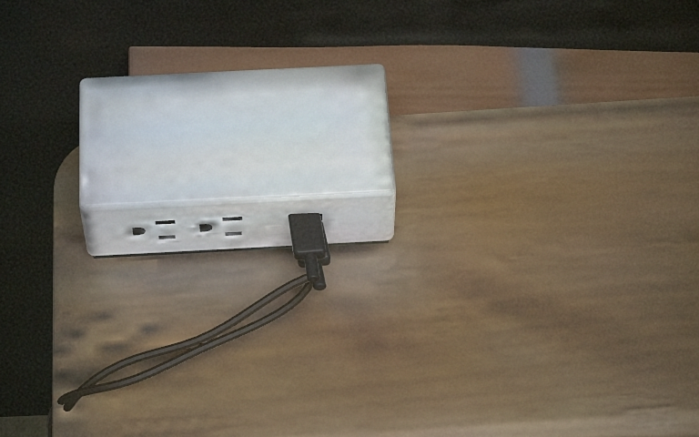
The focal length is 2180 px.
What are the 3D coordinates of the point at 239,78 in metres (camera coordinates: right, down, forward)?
(-0.050, -0.064, 0.996)

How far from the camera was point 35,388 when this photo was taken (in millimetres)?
1472

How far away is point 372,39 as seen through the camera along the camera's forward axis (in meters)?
1.124

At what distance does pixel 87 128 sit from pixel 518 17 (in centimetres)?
24.8

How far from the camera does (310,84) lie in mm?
994

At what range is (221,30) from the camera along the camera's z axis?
1.116m

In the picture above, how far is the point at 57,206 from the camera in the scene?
1.012 metres

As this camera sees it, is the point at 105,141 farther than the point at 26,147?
No

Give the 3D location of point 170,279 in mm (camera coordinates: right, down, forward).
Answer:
(-82, 28, 993)

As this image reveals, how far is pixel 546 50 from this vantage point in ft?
3.705

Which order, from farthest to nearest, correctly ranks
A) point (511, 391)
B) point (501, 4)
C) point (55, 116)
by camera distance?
point (55, 116), point (501, 4), point (511, 391)

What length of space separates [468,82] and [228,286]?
199 mm

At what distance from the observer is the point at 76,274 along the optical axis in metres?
0.993

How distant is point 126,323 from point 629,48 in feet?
1.038

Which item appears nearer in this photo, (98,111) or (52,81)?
(98,111)

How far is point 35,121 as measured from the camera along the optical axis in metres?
1.188

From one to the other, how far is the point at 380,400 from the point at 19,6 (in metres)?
0.292
